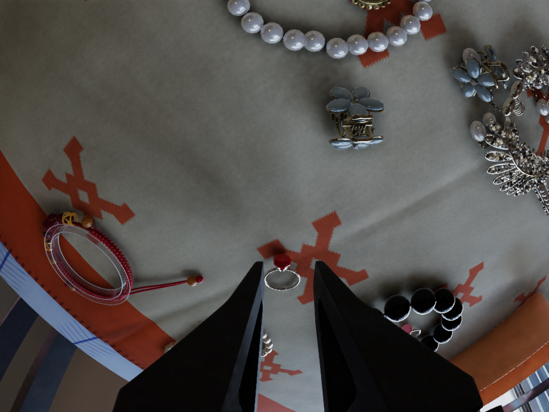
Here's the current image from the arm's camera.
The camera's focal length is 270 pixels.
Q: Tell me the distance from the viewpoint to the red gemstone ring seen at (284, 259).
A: The depth is 11.8 cm.
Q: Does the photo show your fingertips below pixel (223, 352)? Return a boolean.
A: False.
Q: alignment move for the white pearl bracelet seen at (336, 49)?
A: Jog 1.4 cm to the right and 8.3 cm up.
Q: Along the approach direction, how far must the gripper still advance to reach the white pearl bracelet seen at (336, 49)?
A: Close to 0.9 cm.
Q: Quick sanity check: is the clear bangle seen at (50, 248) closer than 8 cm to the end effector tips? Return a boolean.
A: false
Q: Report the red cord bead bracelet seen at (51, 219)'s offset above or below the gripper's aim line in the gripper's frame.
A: In gripper coordinates, the vertical correction needed to align with the red cord bead bracelet seen at (51, 219) is 1.7 cm up.
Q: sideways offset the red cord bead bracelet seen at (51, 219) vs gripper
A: 12.4 cm to the left, more or less.
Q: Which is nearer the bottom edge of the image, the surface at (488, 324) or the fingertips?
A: The surface at (488, 324) is closer to the bottom edge than the fingertips.
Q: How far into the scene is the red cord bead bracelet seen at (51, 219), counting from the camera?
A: Around 10.8 cm.
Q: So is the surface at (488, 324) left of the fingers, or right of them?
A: Right!
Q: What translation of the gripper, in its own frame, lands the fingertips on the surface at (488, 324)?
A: The fingertips will meet the surface at (488, 324) after a gripper-frame move of 18.5 cm to the right, 9.9 cm down and 1.8 cm forward.
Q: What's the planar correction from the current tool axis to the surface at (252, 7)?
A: In the tool frame, pointing the fingers straight at the surface at (252, 7) calls for a shift of 1.3 cm to the left and 9.8 cm up.
